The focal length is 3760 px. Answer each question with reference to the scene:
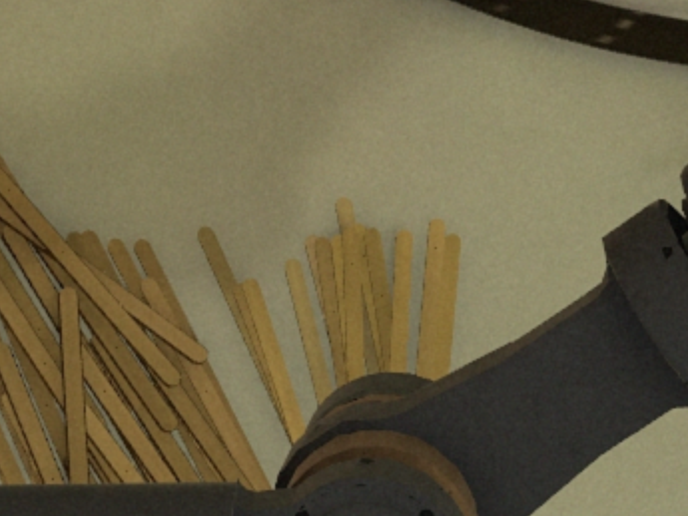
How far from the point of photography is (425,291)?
50.19 inches

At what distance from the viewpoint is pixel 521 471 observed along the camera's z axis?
958 millimetres

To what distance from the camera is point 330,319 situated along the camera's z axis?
4.151ft

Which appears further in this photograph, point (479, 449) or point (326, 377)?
point (326, 377)

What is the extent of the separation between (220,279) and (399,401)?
30.4 cm

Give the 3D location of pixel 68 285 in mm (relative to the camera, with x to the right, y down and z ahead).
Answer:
(-92, 9, 1257)

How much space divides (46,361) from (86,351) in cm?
1.5

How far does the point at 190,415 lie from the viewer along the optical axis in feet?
4.079

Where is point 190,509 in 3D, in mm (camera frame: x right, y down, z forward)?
(-38, 62, 925)

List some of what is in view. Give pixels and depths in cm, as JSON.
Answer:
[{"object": "black braided hose", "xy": [575, 22], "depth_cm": 130.9}]

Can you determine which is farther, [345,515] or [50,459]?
[50,459]

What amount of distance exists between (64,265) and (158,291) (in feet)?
0.107

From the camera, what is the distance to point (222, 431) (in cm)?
124.5

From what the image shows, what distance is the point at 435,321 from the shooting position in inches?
50.04

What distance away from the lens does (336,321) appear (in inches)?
49.81

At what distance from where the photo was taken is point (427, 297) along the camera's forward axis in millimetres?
1274

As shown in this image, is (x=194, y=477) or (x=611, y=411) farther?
(x=194, y=477)

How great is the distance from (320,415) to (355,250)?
27.7cm
